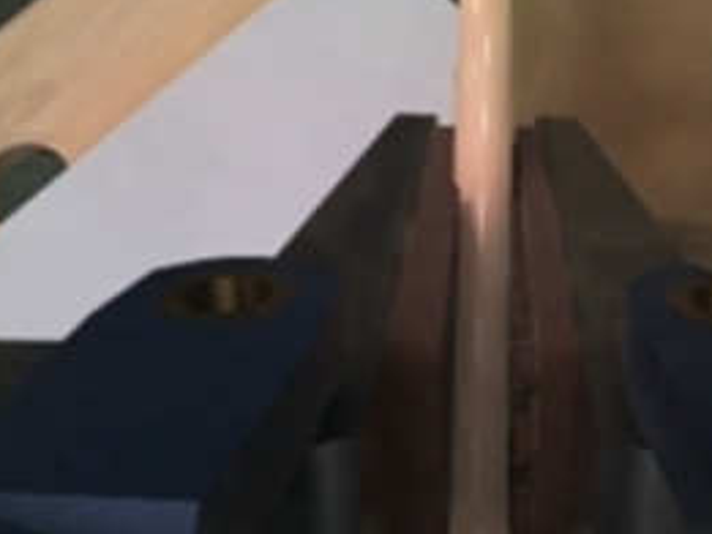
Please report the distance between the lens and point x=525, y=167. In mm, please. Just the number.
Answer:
85
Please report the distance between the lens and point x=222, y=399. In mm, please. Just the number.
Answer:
36
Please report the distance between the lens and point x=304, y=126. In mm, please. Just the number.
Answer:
583
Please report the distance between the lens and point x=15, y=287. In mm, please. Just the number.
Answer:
577
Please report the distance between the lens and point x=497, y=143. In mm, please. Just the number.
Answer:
80
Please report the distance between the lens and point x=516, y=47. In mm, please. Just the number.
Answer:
115
